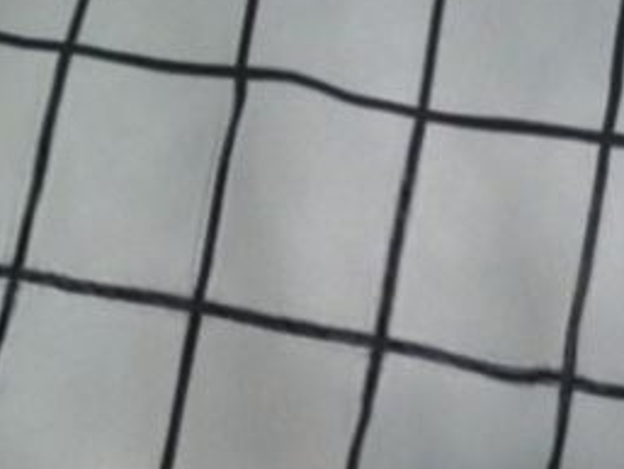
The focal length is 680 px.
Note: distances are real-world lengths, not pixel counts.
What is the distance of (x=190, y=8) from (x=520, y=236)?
0.275ft

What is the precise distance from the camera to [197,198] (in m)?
0.14

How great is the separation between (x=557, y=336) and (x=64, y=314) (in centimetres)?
9.8

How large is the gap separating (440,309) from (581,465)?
4.0cm

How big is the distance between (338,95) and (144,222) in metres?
0.05

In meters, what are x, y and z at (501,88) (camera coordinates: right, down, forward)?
(0.039, -0.030, 0.134)

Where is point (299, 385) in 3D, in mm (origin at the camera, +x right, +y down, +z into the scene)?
(-1, 28, 130)

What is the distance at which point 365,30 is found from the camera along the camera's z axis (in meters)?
0.14

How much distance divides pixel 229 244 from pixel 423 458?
0.06 metres

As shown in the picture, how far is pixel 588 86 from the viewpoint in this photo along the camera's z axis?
0.13m

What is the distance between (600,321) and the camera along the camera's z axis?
0.12m

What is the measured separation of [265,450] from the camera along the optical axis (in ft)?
0.43

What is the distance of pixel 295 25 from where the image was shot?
141mm

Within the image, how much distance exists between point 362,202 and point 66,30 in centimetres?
7.4

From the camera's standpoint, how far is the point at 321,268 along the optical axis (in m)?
0.13

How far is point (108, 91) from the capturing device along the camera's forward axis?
15.4cm

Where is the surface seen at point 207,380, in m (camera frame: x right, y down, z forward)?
(-0.019, 0.029, 0.140)

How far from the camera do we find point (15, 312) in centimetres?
15.1
